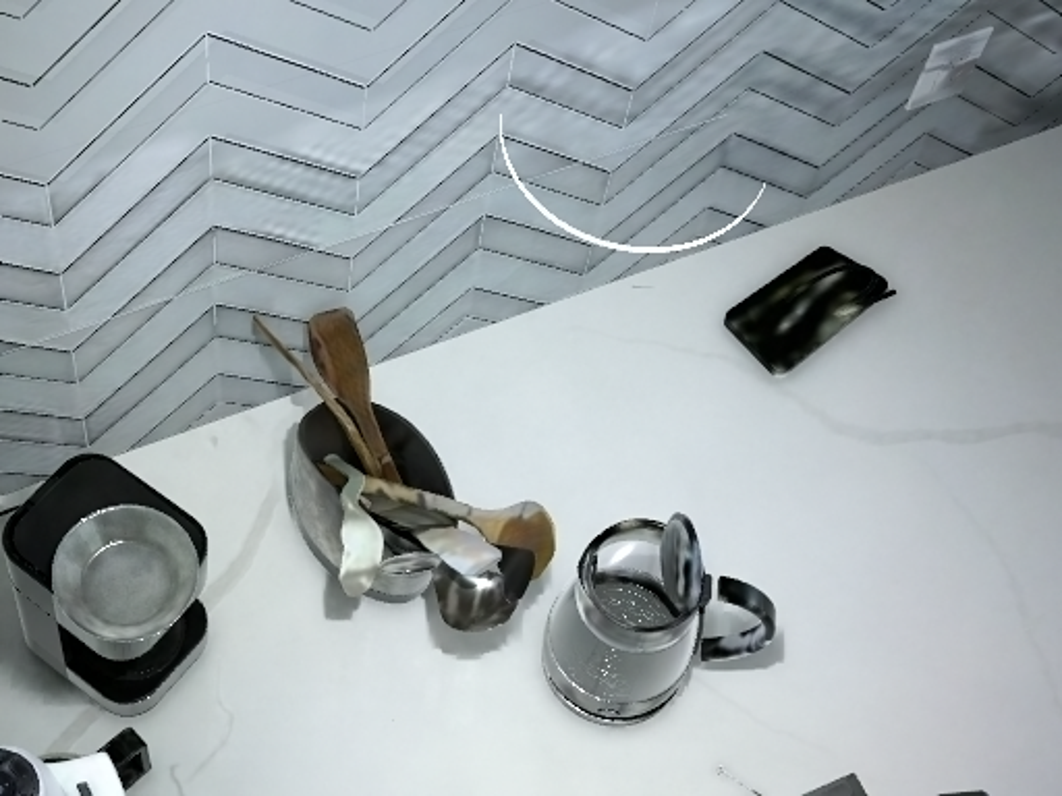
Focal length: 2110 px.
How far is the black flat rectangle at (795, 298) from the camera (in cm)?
255.3
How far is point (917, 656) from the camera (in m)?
2.308
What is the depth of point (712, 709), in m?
2.252
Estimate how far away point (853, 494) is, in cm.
239.1
